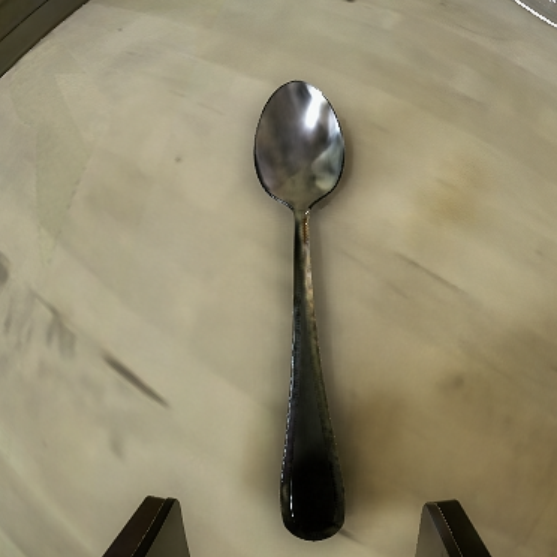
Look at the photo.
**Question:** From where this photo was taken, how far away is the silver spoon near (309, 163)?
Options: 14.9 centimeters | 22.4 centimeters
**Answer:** 14.9 centimeters

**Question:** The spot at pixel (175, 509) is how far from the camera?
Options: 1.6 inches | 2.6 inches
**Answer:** 2.6 inches

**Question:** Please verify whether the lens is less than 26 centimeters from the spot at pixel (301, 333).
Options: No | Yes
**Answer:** Yes

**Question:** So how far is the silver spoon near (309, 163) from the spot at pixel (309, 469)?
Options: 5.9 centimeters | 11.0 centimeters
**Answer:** 11.0 centimeters

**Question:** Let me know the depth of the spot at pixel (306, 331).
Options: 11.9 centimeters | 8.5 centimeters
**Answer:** 11.9 centimeters

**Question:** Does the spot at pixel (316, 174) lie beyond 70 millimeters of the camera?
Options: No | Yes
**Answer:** Yes

